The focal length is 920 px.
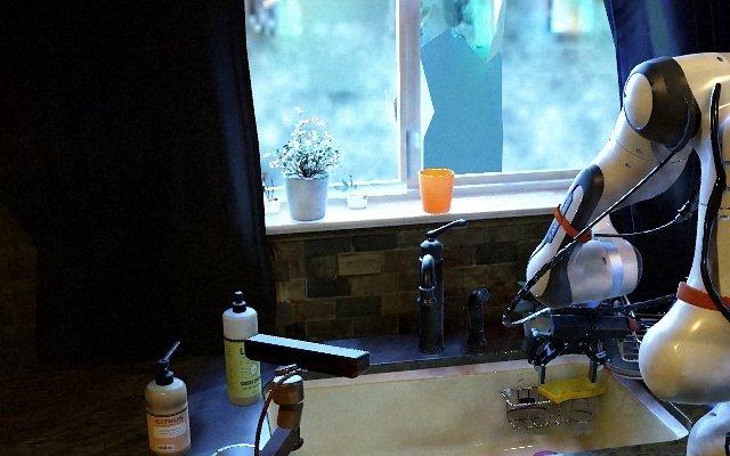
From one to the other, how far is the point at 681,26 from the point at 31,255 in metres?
1.40

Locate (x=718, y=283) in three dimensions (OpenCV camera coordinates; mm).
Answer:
(417, 65, 1081)

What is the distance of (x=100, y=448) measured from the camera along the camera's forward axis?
60.83 inches

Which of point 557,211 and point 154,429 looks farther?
point 154,429

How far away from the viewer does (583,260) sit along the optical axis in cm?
141.6

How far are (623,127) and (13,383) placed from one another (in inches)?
49.37

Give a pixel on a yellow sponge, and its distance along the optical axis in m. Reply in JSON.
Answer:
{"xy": [578, 391], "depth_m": 1.834}

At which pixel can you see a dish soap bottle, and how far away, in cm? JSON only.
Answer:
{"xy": [237, 365], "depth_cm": 165.5}

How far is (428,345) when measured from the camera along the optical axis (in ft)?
6.20

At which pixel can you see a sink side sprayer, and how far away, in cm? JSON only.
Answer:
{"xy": [477, 338], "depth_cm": 191.3}

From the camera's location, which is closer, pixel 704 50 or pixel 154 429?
pixel 154 429

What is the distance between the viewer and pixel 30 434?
1595mm

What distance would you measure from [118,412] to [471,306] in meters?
0.73

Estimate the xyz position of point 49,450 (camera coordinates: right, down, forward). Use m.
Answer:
(-0.531, 0.375, 1.541)

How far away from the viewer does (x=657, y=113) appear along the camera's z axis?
43.37 inches

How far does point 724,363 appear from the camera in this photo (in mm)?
1073

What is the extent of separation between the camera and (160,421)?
1480 millimetres

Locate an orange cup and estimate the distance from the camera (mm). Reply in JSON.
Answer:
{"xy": [438, 187], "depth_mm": 1883}

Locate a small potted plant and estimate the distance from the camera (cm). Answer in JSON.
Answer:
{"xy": [269, 206], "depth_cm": 191.0}

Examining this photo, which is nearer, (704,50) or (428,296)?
(428,296)

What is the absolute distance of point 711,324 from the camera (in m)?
1.08

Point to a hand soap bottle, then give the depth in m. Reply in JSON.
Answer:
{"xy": [160, 413], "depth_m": 1.476}

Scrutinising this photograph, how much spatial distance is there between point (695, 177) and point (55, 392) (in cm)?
139.0
